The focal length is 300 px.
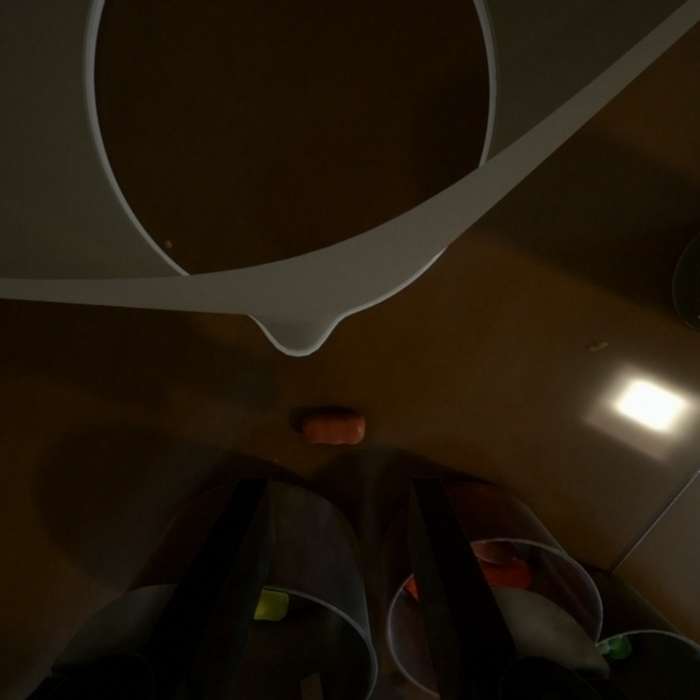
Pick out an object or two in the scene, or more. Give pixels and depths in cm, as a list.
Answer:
- orange jelly sweet (337, 423): 11.1 cm

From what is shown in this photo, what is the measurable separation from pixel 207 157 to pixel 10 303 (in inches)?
3.61

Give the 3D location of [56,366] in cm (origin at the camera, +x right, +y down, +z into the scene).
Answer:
(-11.3, 0.6, 11.5)

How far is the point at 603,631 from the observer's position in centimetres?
10.9

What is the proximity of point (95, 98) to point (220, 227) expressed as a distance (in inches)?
2.11

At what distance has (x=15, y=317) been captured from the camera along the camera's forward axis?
111 mm

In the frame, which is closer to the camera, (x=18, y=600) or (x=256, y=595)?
(x=256, y=595)

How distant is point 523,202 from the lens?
10.1cm

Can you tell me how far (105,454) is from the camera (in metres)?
0.12

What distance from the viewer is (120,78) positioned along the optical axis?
9.4 centimetres

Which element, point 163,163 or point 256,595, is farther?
point 163,163

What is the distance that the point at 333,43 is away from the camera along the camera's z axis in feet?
0.30

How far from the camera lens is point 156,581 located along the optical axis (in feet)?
0.27

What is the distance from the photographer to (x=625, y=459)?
0.399 feet

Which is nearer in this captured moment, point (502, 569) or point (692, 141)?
point (692, 141)

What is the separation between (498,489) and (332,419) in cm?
7.4

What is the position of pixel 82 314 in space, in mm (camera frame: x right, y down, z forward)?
(-99, -13, 110)

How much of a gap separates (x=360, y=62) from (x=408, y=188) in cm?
4.0
